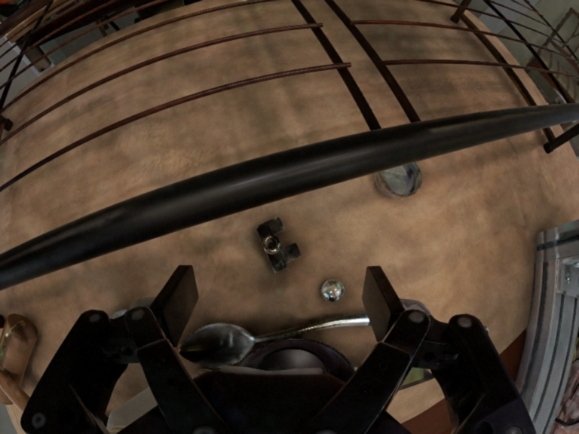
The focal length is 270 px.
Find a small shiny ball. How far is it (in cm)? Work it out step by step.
Pixel: (333, 292)
Opposite edges: (332, 279), (332, 302)
Size in pixels = 302 - 279 = 23 px
Actual size ≈ 1.8 cm
Depth = focal length × actual size / size in pixels = 270 × 1.8 / 23 = 21.1 cm
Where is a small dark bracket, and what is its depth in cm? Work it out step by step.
Pixel: (266, 236)
Opposite edges: (269, 220), (287, 262)
Size in pixels = √((287 - 269)² + (262 - 220)²) = 46 px
Actual size ≈ 3.6 cm
Depth = focal length × actual size / size in pixels = 270 × 3.6 / 46 = 21.1 cm
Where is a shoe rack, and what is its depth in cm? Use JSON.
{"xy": [132, 230], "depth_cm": 6.7}
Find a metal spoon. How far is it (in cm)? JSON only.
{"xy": [204, 353], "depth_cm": 18.6}
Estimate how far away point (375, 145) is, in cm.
7.7
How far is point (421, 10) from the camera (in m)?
0.33
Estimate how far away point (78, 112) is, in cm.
24.2
